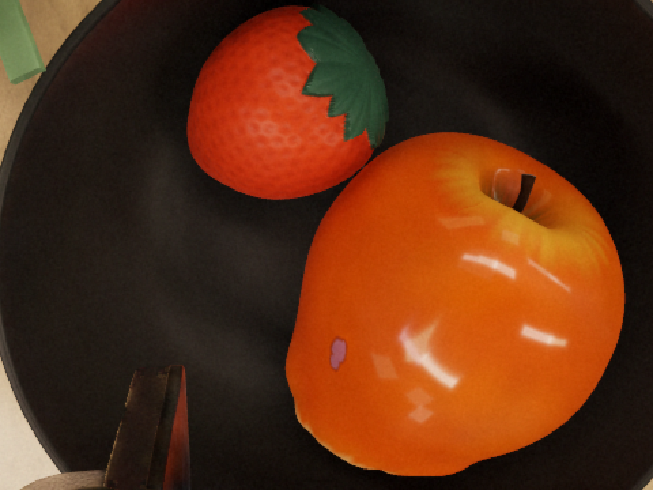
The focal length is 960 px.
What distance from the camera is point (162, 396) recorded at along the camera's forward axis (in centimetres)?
13.2

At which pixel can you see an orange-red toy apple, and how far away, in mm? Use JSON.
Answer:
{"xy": [456, 343], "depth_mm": 206}

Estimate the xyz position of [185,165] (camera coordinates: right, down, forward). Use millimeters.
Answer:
(-39, -22, 264)

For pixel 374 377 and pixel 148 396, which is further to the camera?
pixel 374 377

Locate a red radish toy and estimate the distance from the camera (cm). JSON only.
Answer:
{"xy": [11, 15], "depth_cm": 16.0}

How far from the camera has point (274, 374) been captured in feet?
0.935

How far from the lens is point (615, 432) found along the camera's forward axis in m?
0.250

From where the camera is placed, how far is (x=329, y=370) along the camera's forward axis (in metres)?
0.228

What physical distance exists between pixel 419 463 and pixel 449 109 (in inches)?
3.82

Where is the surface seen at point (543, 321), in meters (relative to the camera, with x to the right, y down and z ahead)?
(0.046, 0.016, 0.205)

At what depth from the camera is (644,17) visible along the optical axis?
0.661 feet

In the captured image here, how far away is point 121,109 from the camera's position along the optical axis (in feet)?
0.790

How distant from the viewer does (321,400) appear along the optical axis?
0.235 m

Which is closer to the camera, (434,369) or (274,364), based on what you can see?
(434,369)

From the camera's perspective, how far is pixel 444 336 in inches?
8.12

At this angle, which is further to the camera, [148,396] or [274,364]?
[274,364]

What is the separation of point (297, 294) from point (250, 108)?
79mm

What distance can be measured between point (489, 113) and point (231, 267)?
8.5 cm

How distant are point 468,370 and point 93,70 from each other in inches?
4.21

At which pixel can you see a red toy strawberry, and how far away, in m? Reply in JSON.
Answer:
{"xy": [295, 71], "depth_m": 0.216}
